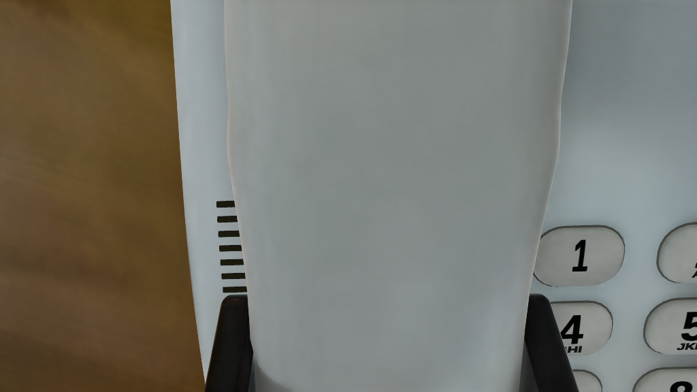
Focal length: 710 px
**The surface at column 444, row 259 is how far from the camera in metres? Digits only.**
0.101

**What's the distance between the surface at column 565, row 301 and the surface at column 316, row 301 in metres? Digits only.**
0.077

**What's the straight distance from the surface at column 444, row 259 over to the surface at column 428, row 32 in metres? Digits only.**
0.032

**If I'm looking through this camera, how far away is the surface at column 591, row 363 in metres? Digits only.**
0.165

